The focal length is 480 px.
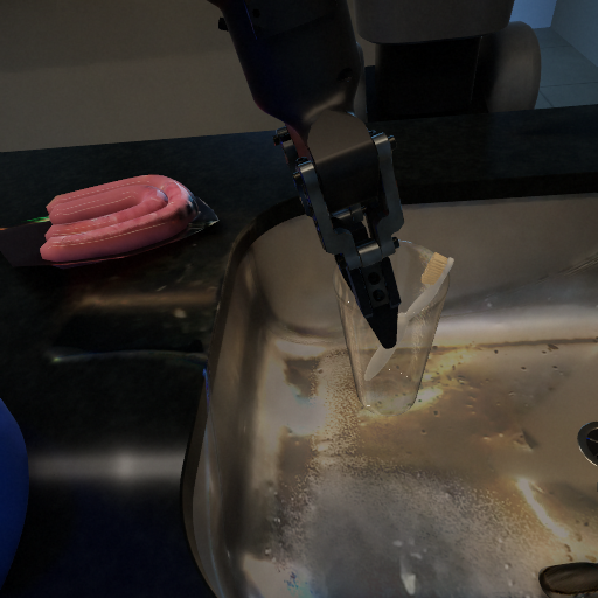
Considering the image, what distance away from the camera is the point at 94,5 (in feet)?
4.942

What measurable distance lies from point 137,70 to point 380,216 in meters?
1.725

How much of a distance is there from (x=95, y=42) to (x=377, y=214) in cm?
174.9

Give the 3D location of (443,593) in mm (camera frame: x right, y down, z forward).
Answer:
(96, 197, 319)

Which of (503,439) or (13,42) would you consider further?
(13,42)

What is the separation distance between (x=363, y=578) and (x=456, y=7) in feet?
1.775

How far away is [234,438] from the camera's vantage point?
340mm

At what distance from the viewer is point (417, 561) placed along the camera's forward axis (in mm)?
335

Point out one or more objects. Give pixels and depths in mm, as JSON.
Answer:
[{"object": "brush", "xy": [429, 276], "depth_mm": 326}, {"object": "pink u-shaped pack", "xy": [82, 216], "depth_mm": 398}]

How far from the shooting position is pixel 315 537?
13.86 inches

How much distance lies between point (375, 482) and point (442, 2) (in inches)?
18.83

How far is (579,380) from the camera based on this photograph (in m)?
0.426

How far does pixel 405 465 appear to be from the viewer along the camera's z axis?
385 millimetres

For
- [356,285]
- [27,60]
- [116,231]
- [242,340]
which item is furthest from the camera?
[27,60]

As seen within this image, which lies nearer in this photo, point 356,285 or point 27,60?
point 356,285

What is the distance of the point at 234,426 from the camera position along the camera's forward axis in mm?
343

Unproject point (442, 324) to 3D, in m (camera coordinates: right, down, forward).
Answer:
(0.144, 0.025, 0.478)

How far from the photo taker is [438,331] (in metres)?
0.476
